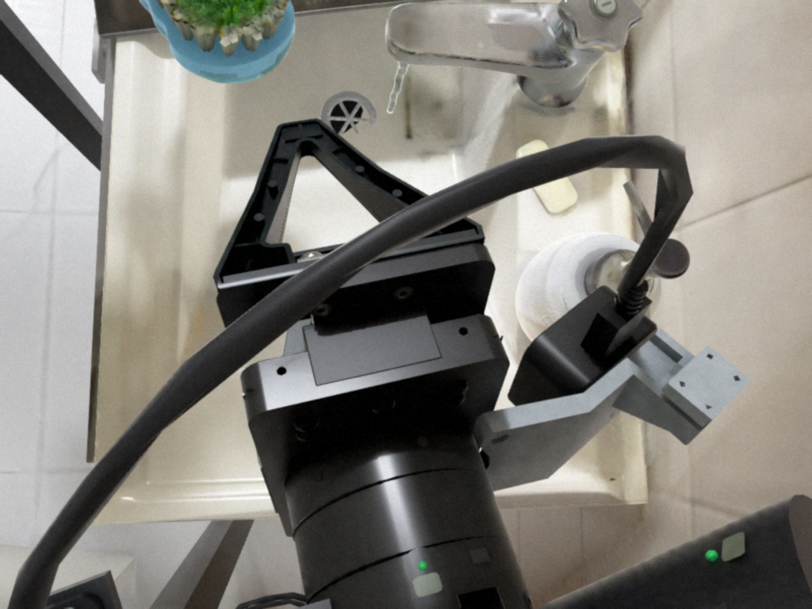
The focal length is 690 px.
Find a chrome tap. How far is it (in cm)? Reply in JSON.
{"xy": [522, 38], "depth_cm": 42.1}
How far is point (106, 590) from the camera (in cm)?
40.1
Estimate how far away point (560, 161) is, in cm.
10.8
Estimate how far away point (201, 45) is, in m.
0.320
